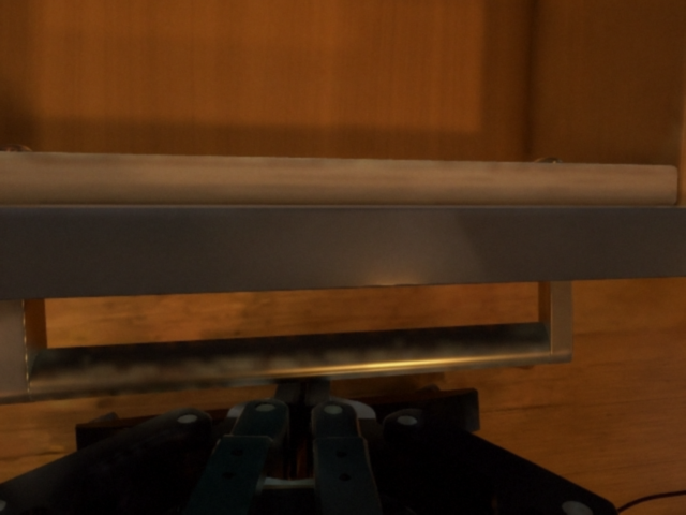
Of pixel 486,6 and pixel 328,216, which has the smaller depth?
Pixel 328,216
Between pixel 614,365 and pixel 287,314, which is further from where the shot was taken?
Pixel 614,365
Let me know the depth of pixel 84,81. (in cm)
About 23.6cm
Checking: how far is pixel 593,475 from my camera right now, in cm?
About 124.9cm
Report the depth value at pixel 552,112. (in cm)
About 26.9cm
